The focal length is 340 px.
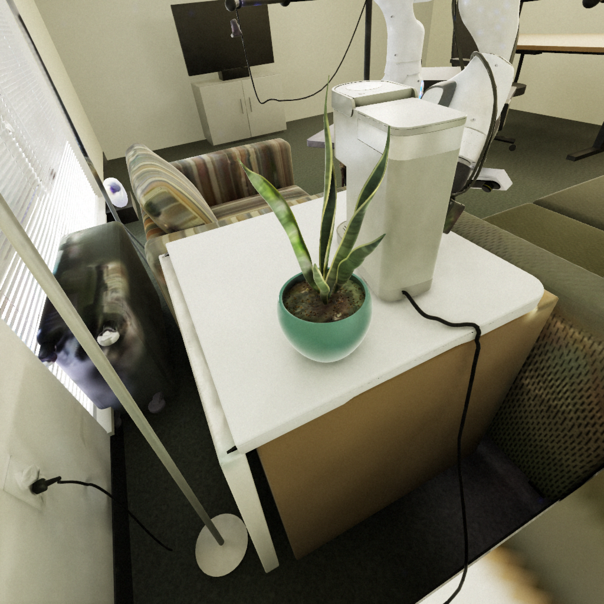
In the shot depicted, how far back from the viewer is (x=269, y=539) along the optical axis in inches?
26.70

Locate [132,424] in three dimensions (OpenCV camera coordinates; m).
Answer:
(-0.625, 0.453, 1.238)

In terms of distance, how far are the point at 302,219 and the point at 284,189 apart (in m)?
0.863

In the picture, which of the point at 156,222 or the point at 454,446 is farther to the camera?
the point at 156,222

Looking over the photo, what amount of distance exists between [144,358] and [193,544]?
0.562m

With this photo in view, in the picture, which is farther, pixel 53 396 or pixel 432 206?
pixel 53 396

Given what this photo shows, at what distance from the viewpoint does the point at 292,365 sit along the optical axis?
52.2cm

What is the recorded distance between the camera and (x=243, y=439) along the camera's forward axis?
439 mm

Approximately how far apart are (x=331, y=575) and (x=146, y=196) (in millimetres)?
1118

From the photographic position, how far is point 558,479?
0.833 meters

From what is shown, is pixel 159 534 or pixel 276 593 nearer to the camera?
pixel 276 593

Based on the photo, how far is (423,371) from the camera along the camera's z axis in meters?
0.566

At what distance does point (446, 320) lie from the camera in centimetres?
56.6

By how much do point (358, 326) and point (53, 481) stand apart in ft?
2.238

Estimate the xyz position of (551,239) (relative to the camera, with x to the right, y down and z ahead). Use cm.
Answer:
(82.4, -20.6, 111.1)

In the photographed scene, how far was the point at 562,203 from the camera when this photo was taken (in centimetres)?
130.6

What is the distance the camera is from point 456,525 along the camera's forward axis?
0.917 meters
